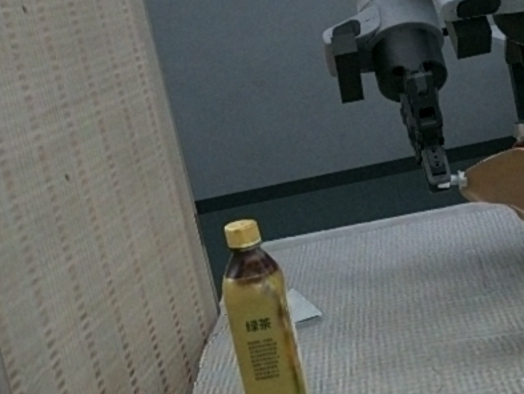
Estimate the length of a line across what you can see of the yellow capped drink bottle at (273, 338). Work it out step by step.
Actual size ≈ 6.0 cm
Edges: (234, 347), (296, 334)
Size in the image = √((296 - 234)² + (347 - 334)²) = 63 px
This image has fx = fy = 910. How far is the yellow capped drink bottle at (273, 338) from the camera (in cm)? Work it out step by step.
Distance = focal length × actual size / size in the image = 910 × 6.0 / 63 = 86.7 cm
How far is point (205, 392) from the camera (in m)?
1.005
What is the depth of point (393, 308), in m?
1.126
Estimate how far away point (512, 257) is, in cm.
120.8
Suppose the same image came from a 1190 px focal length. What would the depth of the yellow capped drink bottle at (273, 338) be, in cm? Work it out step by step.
Distance = focal length × actual size / size in the image = 1190 × 6.0 / 63 = 113.3 cm
